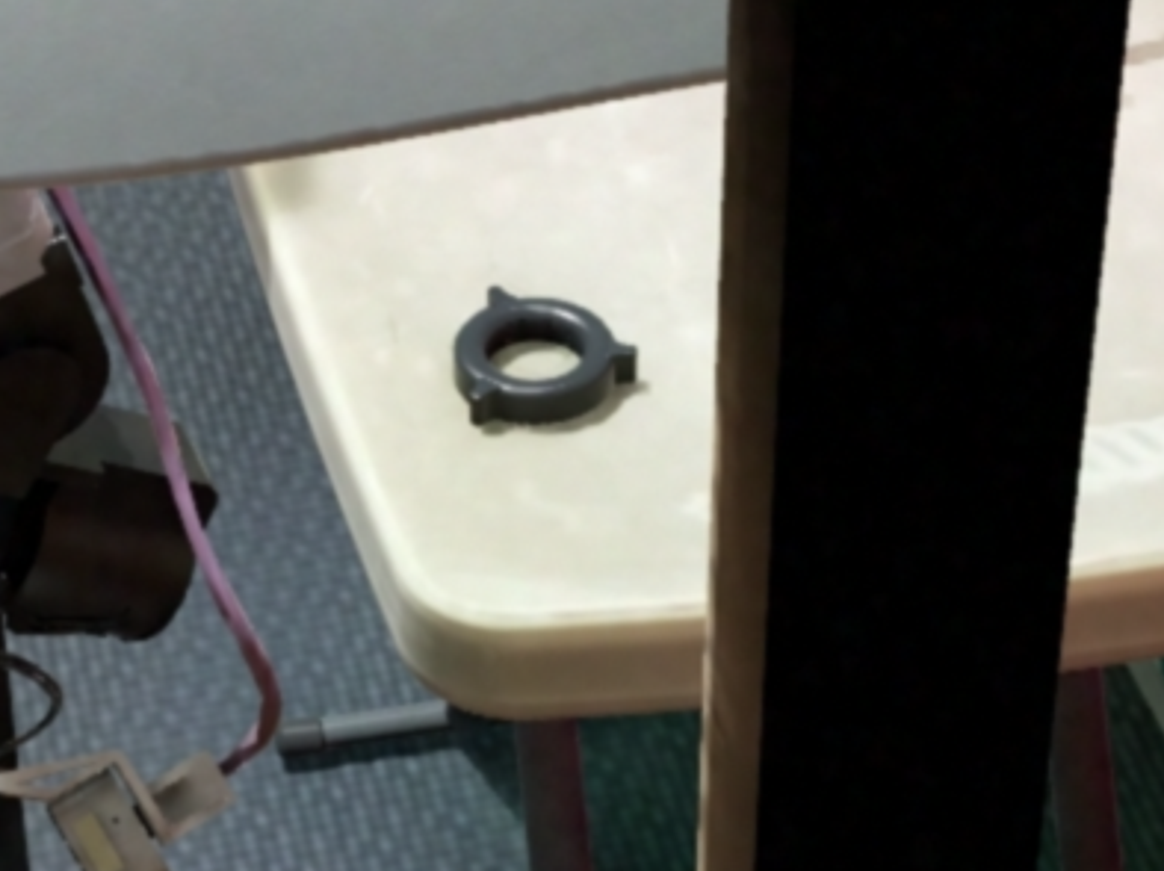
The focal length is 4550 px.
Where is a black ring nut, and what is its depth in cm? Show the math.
Location: (506, 311)
Opposite edges: (452, 357), (637, 357)
Size in the image = 637 − 452 = 185 px
Physical size ≈ 6.1 cm
Distance = focal length × physical size ÷ size in the image = 4550 × 6.1 ÷ 185 = 150.0 cm
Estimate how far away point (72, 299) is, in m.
1.392
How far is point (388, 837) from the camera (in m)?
2.363
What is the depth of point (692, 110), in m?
1.628
